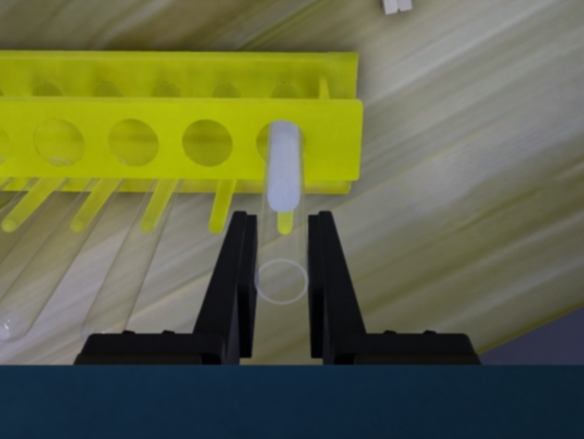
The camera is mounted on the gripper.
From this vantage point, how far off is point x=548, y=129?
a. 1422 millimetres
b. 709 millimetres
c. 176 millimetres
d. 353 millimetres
d.
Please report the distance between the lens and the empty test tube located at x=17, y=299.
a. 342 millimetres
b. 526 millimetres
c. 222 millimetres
c.
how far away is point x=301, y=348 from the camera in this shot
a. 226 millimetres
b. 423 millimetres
b.
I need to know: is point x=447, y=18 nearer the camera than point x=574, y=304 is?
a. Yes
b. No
a.
